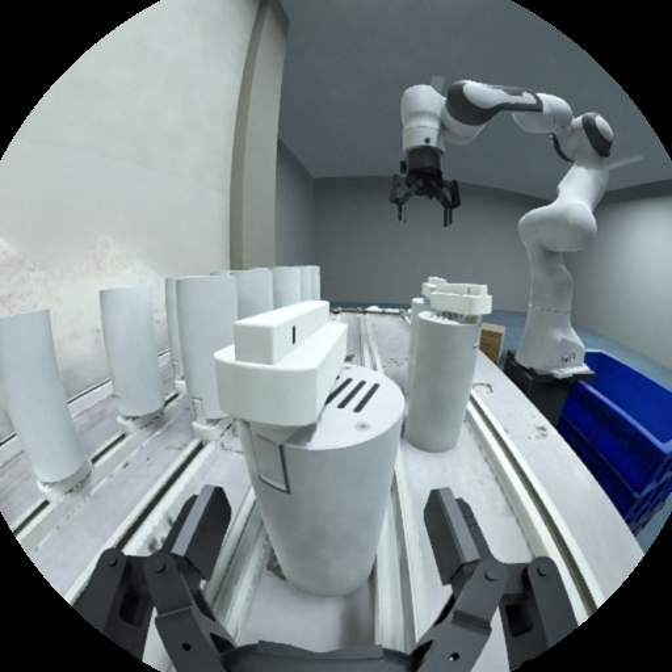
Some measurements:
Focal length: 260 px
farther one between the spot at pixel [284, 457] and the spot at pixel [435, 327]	the spot at pixel [435, 327]
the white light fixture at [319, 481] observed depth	8.2 centimeters
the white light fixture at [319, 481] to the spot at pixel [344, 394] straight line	4.1 centimeters
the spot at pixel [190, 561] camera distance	5.2 centimeters
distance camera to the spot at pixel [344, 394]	11.2 centimeters
